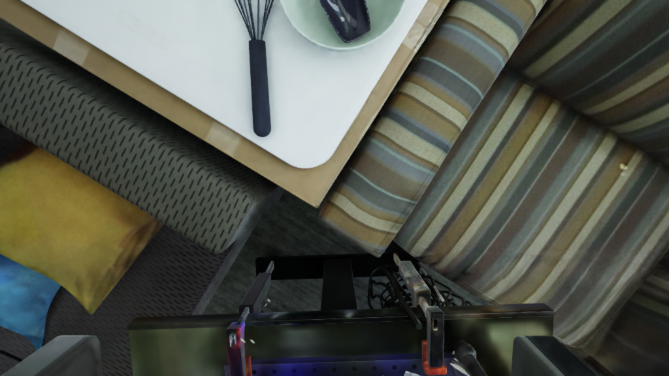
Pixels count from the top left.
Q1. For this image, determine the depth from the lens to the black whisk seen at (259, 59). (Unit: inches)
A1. 17.6

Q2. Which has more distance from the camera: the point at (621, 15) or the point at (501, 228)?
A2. point at (501, 228)

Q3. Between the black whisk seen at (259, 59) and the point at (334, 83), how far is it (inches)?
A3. 4.1

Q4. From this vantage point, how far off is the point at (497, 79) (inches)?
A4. 28.1

